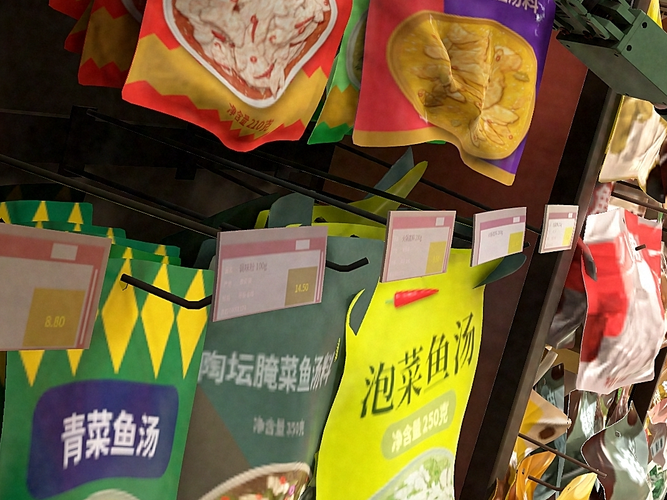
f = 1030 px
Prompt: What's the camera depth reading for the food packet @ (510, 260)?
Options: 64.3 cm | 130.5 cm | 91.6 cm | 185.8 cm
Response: 91.6 cm

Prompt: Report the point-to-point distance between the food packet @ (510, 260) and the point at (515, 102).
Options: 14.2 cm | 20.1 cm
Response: 14.2 cm

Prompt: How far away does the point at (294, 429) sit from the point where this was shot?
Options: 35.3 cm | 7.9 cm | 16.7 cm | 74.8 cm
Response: 74.8 cm

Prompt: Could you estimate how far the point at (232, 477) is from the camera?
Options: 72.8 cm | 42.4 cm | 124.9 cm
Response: 72.8 cm

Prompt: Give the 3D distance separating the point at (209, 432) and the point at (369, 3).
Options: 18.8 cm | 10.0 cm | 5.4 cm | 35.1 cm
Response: 35.1 cm

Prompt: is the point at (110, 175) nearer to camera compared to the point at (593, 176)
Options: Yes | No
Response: Yes

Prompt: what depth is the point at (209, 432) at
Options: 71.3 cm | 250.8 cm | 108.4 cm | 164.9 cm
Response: 71.3 cm

